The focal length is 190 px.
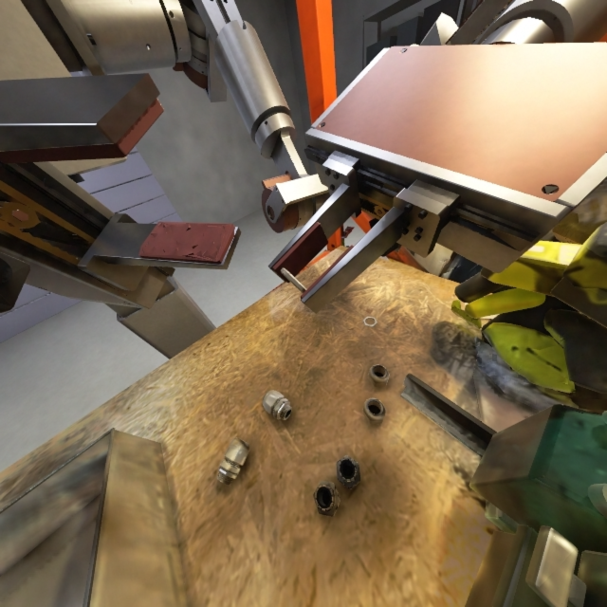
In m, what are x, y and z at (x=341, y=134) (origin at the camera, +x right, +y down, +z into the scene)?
(0.025, -0.111, 0.125)

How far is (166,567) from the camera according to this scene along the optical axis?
197 mm

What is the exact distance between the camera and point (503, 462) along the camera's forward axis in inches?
5.64

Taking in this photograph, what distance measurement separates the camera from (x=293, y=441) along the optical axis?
27.4 cm

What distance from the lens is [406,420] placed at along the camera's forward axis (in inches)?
10.41

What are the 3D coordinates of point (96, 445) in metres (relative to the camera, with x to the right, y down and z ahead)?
(-0.263, 0.180, 0.242)

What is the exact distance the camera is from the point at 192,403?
13.63 inches

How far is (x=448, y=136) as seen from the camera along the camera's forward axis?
0.10 metres

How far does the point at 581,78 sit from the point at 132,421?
1.932 ft

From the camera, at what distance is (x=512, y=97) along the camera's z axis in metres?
0.09

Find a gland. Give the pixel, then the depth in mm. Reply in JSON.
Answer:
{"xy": [235, 450], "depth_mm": 254}

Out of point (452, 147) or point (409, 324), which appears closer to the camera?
point (452, 147)

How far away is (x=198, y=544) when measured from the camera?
0.22 m

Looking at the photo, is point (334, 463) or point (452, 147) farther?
point (334, 463)

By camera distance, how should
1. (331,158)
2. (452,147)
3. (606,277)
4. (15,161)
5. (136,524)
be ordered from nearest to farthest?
(15,161) < (452,147) < (331,158) < (606,277) < (136,524)

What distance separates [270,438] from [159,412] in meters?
0.22

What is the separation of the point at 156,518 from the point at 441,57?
0.48 meters

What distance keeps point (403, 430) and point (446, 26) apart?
0.44 m
